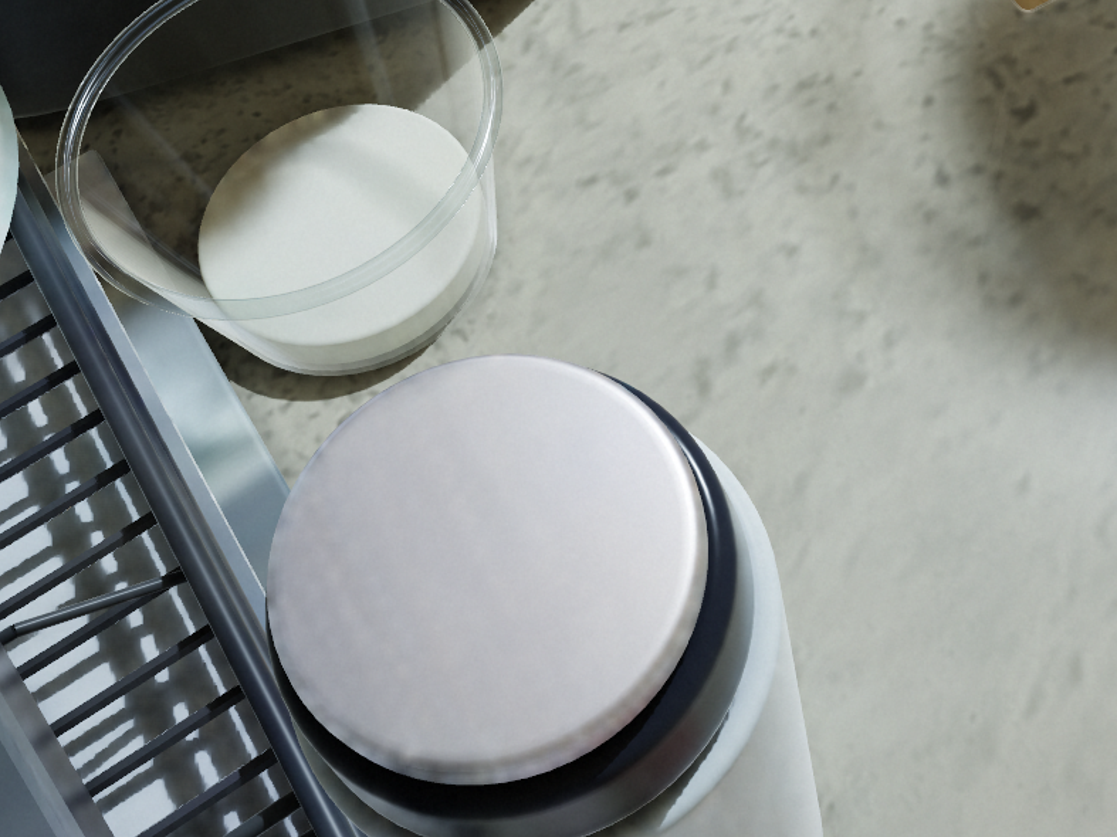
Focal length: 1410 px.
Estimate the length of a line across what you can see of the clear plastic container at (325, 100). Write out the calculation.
True span ≈ 13.2 cm
Opposite edges: (105, 49), (496, 237)
Span in the image = √((496 − 105)² + (237 − 49)²) = 434 px
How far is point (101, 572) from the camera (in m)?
0.374
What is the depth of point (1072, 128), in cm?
46.6
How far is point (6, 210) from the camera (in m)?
0.370
